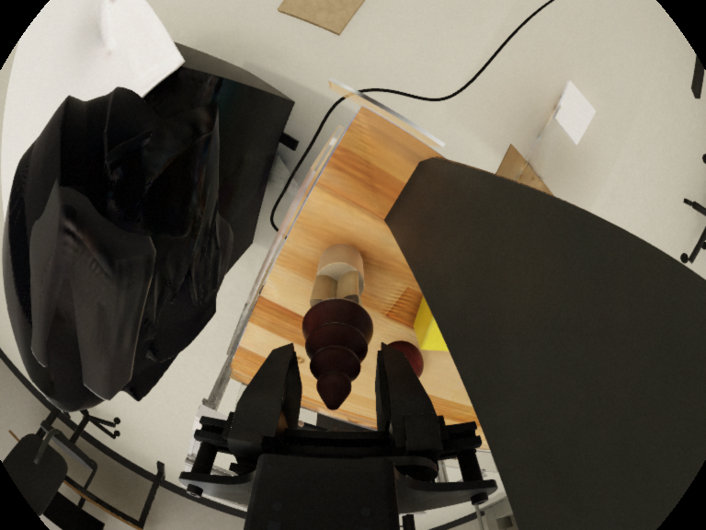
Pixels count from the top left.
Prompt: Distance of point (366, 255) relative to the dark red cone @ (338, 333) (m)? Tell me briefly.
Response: About 0.082 m.

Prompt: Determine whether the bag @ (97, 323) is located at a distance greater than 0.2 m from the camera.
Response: no

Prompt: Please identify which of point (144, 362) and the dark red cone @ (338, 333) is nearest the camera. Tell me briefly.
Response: The dark red cone @ (338, 333) is in front.

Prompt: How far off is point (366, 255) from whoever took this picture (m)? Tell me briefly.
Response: 0.183 m, roughly.

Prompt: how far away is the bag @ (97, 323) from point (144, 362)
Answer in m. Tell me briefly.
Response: Straight line: 0.111 m.

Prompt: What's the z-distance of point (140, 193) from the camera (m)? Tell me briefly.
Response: Looks like 0.152 m.

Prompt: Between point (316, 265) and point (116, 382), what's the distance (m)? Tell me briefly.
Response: Just about 0.172 m.

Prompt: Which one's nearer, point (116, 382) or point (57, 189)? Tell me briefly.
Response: Going with point (57, 189).

